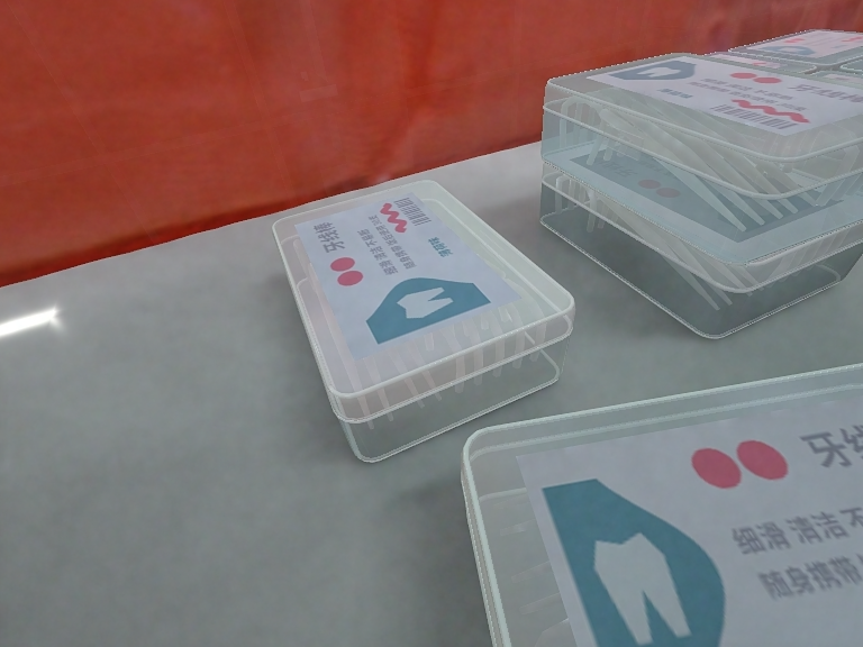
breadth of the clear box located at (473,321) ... 2.2 inches
